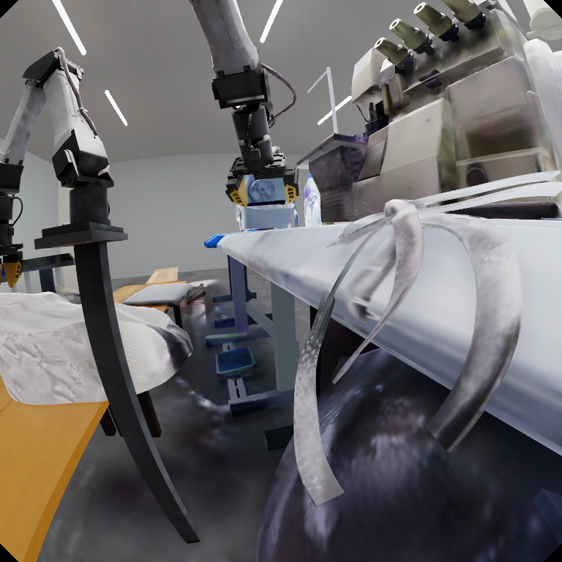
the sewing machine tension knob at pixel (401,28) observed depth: 149 mm
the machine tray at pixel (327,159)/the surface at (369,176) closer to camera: the surface at (369,176)
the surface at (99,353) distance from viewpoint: 327 mm
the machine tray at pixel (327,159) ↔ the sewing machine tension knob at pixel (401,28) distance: 181 mm
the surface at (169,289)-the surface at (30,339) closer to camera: the surface at (30,339)
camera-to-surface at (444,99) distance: 154 mm
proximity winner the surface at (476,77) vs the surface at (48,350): the surface at (476,77)
